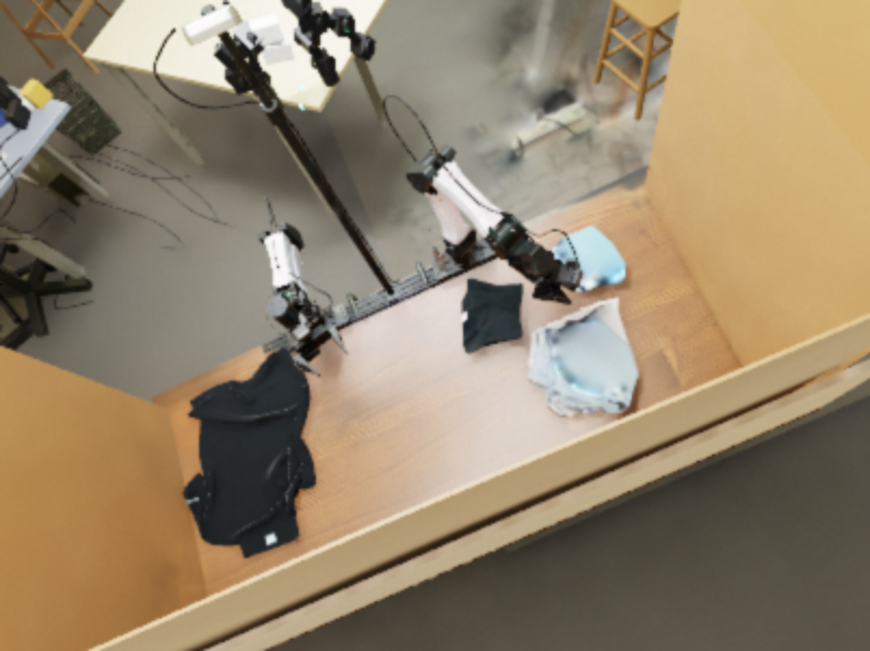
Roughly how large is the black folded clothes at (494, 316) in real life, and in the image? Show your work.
Real span ≈ 17.5 cm
Edge pixels: (460, 316), (521, 316)
Apparent span = 521 - 460 = 61 px
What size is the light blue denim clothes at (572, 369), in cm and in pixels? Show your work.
Real span ≈ 27.9 cm
Edge pixels: (528, 375), (635, 361)
Apparent span = √((635 - 528)² + (375 - 361)²) = 108 px
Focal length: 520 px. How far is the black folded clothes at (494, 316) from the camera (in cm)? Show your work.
Depth = focal length · real span / apparent span = 520 · 17.5 / 61 = 149.2 cm
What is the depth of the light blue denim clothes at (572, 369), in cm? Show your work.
Depth = focal length · real span / apparent span = 520 · 27.9 / 108 = 134.3 cm
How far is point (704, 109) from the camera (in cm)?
110.4
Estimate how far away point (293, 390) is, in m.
1.59
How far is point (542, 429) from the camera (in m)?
1.40
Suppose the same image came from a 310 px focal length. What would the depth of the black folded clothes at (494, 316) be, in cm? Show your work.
Depth = focal length · real span / apparent span = 310 · 17.5 / 61 = 88.9 cm
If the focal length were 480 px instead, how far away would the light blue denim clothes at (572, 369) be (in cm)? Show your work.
Depth = focal length · real span / apparent span = 480 · 27.9 / 108 = 124.0 cm
